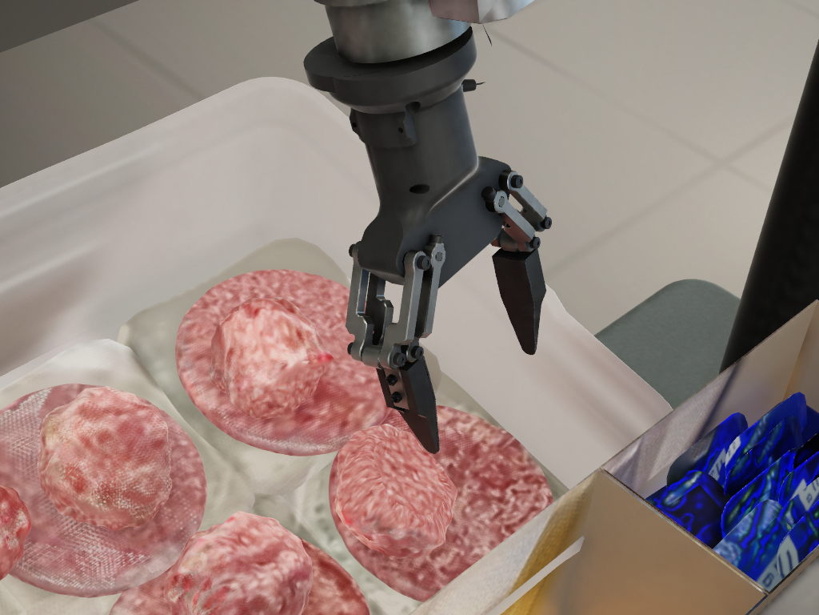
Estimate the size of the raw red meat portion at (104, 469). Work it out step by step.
Actual span ≈ 8.0 cm
Edge pixels: (104, 386), (104, 526)
Apparent span = 526 - 386 = 140 px
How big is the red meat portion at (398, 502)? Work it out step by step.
Actual span ≈ 8.0 cm
Edge pixels: (345, 444), (439, 546)
Apparent span = √((439 - 345)² + (546 - 444)²) = 139 px
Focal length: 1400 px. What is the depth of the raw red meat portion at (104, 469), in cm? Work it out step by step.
Depth = focal length × actual span / apparent span = 1400 × 8.0 / 140 = 80.0 cm
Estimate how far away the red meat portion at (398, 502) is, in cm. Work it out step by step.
Depth = focal length × actual span / apparent span = 1400 × 8.0 / 139 = 80.6 cm
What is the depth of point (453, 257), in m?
0.658
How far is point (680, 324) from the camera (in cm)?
182.8
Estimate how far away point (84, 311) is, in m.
0.934
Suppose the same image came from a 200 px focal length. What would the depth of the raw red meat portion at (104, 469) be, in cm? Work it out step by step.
Depth = focal length × actual span / apparent span = 200 × 8.0 / 140 = 11.4 cm
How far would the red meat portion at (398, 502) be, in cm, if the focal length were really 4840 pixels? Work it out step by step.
Depth = focal length × actual span / apparent span = 4840 × 8.0 / 139 = 278.6 cm
